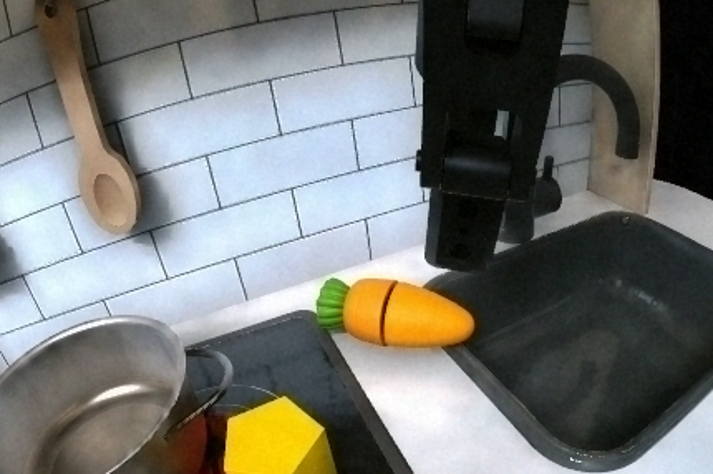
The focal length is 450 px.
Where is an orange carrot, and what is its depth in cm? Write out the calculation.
Position in the image: (445, 322)
Endpoints: (385, 312), (473, 323)
Span in the image = sqrt((473 - 385)**2 + (323 - 312)**2) = 89 px
Physical span ~ 4.7 cm
Depth = focal length * physical span / span in the image = 450 * 4.7 / 89 = 23.8 cm
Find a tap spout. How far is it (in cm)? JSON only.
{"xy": [604, 75], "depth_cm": 26.1}
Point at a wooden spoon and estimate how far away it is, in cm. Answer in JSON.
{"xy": [58, 32], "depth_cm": 18.6}
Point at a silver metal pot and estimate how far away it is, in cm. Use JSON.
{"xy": [100, 423], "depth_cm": 22.8}
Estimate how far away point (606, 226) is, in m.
0.331
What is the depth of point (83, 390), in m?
0.237
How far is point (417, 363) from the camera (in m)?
0.238
